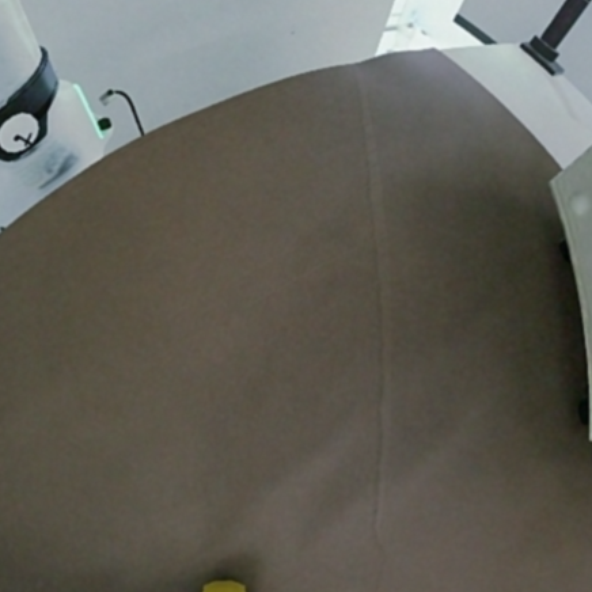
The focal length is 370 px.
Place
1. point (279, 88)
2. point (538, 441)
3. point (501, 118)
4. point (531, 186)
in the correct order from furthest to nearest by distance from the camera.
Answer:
point (501, 118) → point (531, 186) → point (279, 88) → point (538, 441)

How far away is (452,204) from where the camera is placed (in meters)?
0.254

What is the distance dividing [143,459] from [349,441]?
0.106 m

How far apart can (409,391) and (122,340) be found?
0.158 meters

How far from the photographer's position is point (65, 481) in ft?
0.475

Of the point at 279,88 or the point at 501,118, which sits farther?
the point at 501,118

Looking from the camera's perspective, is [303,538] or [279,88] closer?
[303,538]

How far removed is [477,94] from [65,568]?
0.514 m

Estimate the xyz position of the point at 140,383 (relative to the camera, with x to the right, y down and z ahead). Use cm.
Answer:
(-7.8, 4.3, 17.1)

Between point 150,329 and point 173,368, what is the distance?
0.025 meters

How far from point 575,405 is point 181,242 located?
296mm

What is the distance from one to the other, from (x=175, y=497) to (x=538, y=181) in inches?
15.14

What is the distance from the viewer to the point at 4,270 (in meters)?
0.178

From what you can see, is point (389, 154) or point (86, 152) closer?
point (389, 154)

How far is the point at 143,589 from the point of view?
0.132 metres

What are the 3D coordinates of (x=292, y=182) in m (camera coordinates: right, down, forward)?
(0.000, -0.073, 0.232)

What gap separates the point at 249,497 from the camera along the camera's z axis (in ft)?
0.529

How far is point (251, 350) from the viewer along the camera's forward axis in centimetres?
18.8

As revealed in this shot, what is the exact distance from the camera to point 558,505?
19.1cm

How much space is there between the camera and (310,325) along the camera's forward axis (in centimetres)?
19.9

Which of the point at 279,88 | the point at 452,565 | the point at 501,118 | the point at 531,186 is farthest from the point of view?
the point at 501,118

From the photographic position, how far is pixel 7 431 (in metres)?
0.147

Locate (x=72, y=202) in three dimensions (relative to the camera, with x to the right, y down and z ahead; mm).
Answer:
(-134, -64, 198)
